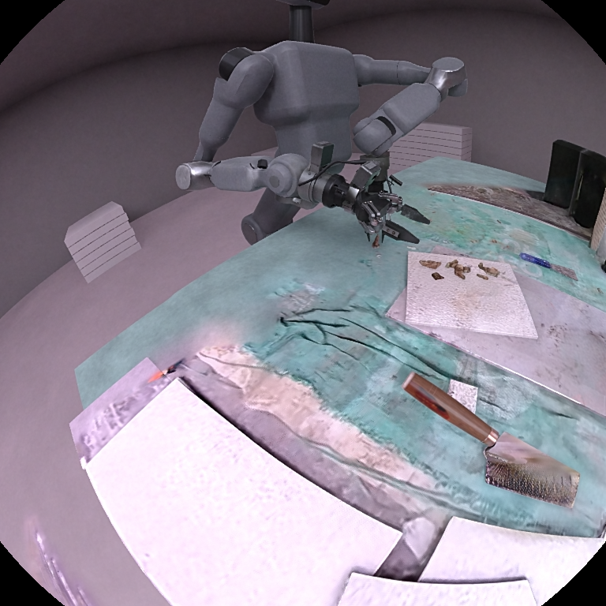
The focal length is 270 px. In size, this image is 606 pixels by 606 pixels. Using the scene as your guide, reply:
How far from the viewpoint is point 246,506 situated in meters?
0.281

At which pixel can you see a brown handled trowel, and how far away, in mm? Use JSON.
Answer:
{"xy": [519, 475], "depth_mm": 232}

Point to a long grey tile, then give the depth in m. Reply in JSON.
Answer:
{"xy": [574, 328], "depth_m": 0.377}

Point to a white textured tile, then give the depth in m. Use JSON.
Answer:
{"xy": [499, 311], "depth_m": 0.459}

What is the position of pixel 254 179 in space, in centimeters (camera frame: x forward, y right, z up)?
(52.3, -10.4, 26.6)

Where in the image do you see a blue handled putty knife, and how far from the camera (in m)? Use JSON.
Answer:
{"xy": [570, 274], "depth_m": 0.504}

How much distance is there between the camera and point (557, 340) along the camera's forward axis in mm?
373

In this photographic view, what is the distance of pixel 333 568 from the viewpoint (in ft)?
0.677

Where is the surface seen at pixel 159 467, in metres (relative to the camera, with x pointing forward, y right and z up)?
(0.330, -0.233, -0.268)

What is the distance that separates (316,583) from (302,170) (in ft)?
2.185

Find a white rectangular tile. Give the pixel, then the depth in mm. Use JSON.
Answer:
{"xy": [466, 551], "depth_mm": 176}

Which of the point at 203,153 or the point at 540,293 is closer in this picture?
the point at 540,293

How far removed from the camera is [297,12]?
0.402 meters

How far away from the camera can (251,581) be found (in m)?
0.196

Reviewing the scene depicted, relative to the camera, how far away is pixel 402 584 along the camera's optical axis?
16.5 centimetres

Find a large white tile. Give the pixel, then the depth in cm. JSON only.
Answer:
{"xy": [173, 491], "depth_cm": 30.0}

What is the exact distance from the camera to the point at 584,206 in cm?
65.2

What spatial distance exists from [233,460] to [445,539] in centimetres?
31.6

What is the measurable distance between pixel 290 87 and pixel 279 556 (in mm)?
869

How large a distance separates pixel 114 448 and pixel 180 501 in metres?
0.184

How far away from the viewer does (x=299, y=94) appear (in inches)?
19.60

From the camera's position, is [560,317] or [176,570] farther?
[560,317]

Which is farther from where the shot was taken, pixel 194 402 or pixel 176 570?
pixel 194 402
